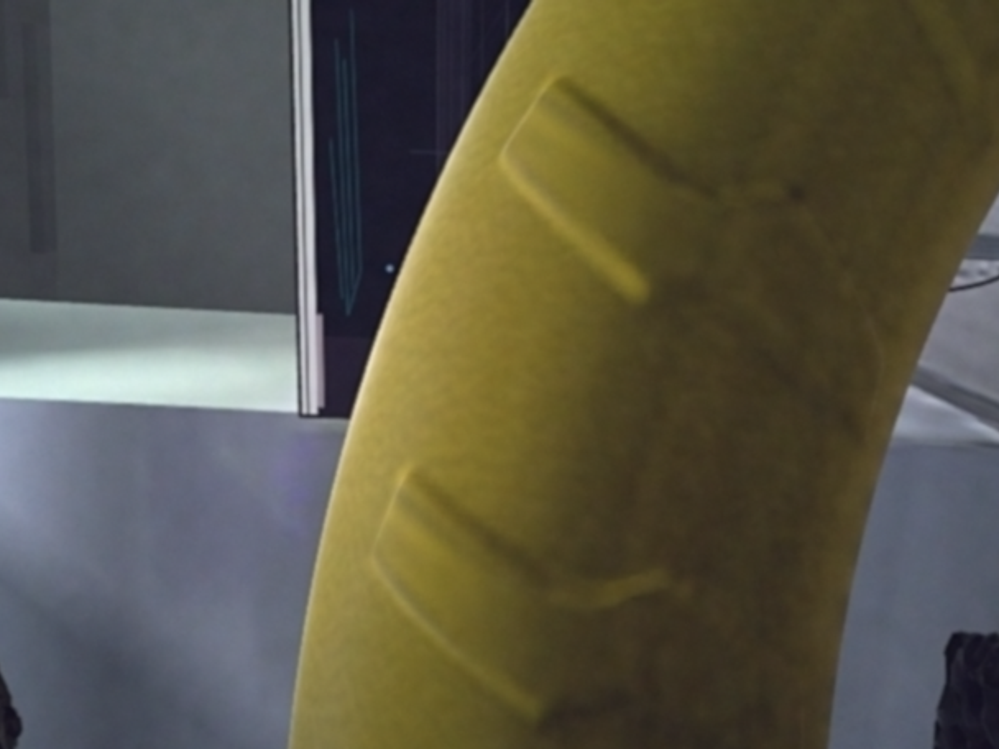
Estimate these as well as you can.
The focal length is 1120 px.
**Question:** Estimate the left/right move needed to align the gripper with point (589, 9). Measure in cm.
**Answer:** Estimate: 0.9 cm right.

**Question:** From the fingertips, how far forward (along the gripper axis) is point (569, 51) (cm)?
**Answer:** 0.7 cm in the pointing direction.

**Question:** Which side of the fingers is point (569, 51) on, and how far over (cm)?
**Answer:** Should be 0.8 cm right.

**Question:** Give the along-axis distance from the fingertip plane to point (589, 9). Measure in cm.
**Answer:** 0.9 cm more.

**Question:** Compute the distance from the fingertips to point (510, 61). Measure in cm.
**Answer:** I estimate 5.3 cm.

